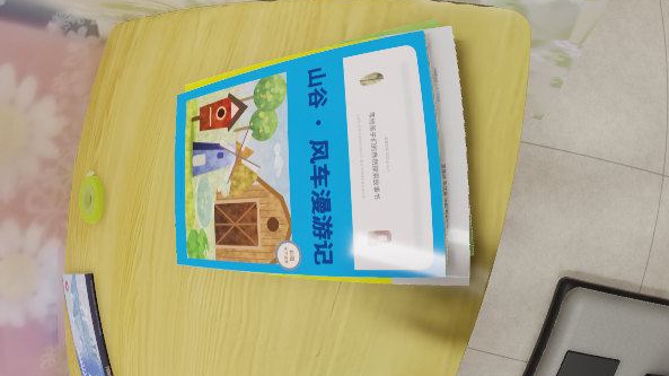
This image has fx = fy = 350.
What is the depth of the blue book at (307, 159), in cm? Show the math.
Physical size ≈ 15.2 cm
Endpoints: (303, 56), (313, 275)
Size in pixels = √((313 − 303)² + (275 − 56)²) = 219 px
Depth = focal length × physical size / size in pixels = 350 × 15.2 / 219 = 24.3 cm
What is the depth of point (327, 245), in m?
0.222
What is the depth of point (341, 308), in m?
0.261
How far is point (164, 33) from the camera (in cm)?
39.2
